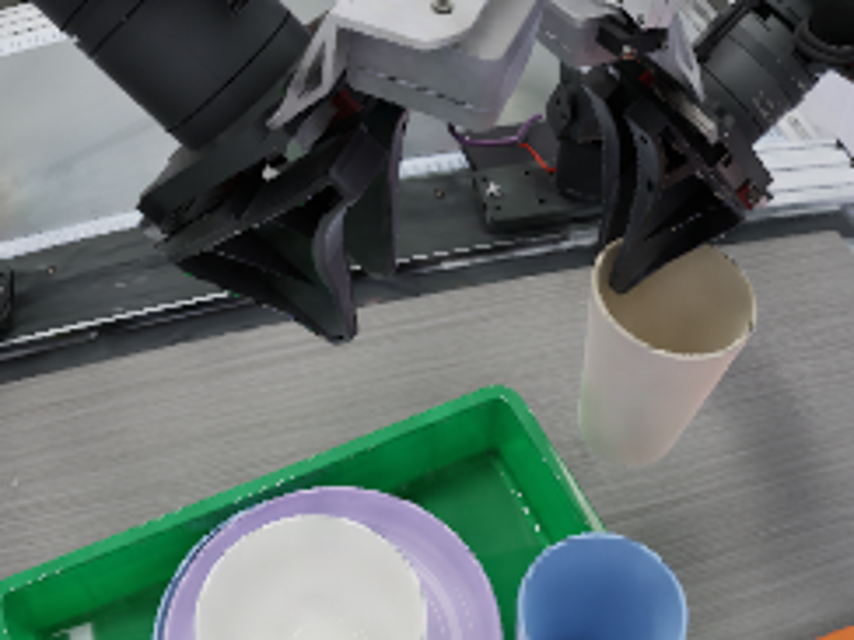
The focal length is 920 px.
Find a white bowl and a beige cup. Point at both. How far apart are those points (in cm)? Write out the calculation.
White bowl: at (278, 610), depth ≈ 51.9 cm
Beige cup: at (691, 295), depth ≈ 48.7 cm
Offset across the image ≈ 29.3 cm
Depth offset = 51.9 − 48.7 = 3.2 cm
Distance = √(offset across the image² + depth offset²) = √(29.3² + 3.2²) = 29.5 cm
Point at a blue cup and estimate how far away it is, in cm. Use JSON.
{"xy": [614, 631], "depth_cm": 52.7}
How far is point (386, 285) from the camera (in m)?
0.757
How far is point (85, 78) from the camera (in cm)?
92.2
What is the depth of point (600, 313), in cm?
43.8
